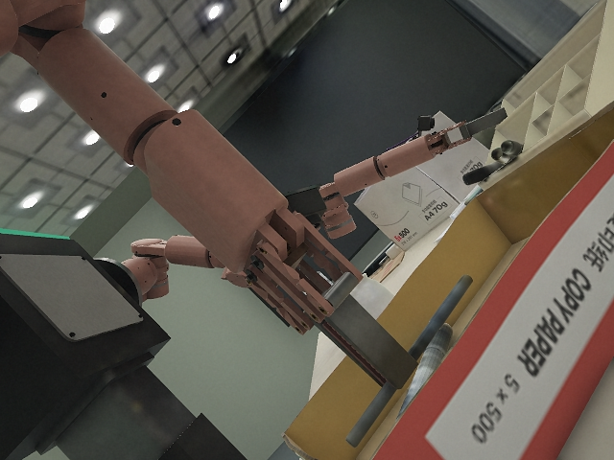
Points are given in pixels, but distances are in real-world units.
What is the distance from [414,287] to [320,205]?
21.0cm

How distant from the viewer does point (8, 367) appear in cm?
52.7

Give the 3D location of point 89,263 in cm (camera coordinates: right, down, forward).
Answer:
(-41.0, 6.2, 79.3)

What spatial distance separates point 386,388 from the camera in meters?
0.252

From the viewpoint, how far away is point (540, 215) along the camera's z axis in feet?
1.424

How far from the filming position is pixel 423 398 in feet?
0.626

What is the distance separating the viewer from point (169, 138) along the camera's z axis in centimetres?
23.8

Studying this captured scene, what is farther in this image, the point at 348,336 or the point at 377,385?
the point at 377,385

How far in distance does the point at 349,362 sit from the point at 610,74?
1.380ft

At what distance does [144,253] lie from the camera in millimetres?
1053

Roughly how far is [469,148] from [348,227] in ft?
1.843

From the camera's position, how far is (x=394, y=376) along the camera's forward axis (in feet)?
0.814

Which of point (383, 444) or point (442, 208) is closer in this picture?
point (383, 444)

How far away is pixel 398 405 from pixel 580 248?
0.770ft

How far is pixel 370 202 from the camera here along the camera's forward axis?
1305mm

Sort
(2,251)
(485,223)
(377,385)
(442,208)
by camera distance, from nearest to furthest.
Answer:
(377,385) < (485,223) < (2,251) < (442,208)

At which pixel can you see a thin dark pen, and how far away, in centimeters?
(453, 299), 28.6 centimeters

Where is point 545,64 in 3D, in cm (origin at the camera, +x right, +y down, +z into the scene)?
(34.5, -24.0, 60.9)
